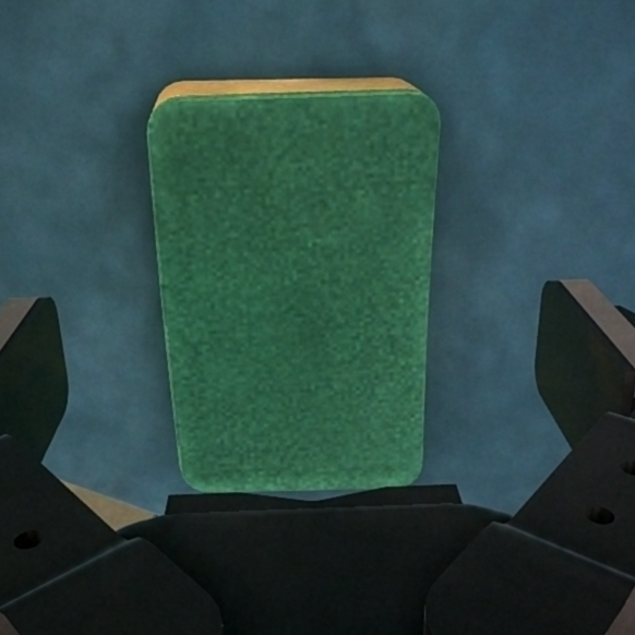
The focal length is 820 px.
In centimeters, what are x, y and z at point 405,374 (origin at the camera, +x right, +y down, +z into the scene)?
(2.3, 1.5, 21.9)

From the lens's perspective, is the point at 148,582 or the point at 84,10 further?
the point at 84,10

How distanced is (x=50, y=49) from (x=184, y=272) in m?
0.067

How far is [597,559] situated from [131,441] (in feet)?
0.676

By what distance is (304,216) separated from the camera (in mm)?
199

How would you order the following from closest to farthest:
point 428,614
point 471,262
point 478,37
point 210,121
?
point 428,614 → point 210,121 → point 478,37 → point 471,262

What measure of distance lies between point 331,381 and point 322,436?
0.056 feet

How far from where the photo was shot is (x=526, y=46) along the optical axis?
21.3 centimetres

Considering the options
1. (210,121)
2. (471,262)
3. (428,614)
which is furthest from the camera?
(471,262)

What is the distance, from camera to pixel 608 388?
11.6 cm

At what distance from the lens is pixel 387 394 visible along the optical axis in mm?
221

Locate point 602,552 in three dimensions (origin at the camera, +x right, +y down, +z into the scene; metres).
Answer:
(0.024, 0.019, 0.068)

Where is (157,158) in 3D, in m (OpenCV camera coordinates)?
(-0.037, -0.037, 0.192)

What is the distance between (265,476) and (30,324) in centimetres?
11.4

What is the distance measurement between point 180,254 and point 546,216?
0.103m

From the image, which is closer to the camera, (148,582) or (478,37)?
(148,582)

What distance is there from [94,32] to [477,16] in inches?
3.85

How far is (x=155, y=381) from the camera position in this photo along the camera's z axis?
248 millimetres

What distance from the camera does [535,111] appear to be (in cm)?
22.0

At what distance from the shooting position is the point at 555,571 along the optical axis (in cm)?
6.3

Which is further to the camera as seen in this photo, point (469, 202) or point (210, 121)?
point (469, 202)

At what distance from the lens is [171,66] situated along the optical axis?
21.2 cm

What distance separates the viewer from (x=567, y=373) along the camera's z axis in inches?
5.24
